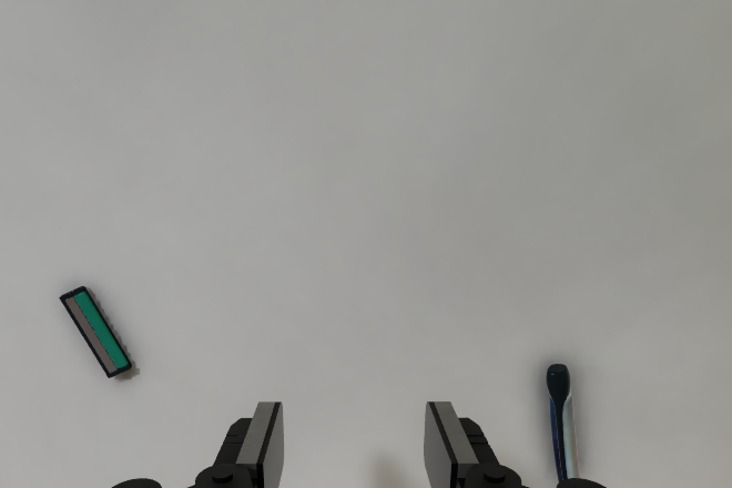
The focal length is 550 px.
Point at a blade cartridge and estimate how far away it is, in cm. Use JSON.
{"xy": [100, 331], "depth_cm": 22.1}
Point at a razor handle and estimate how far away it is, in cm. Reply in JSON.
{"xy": [567, 426], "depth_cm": 23.2}
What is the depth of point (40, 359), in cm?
23.0
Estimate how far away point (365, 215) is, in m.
0.215
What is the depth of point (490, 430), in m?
0.244
